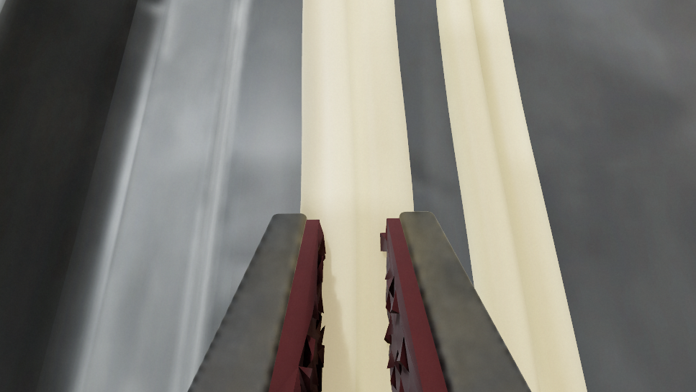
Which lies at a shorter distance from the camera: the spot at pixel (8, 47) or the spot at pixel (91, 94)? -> the spot at pixel (8, 47)
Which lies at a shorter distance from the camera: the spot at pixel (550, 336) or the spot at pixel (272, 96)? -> the spot at pixel (550, 336)
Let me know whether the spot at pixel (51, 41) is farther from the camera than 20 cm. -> no
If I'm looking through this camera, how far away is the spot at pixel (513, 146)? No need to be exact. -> 12 cm
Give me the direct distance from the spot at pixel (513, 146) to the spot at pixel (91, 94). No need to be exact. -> 12 cm
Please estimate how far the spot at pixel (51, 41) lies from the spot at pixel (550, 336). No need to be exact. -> 14 cm
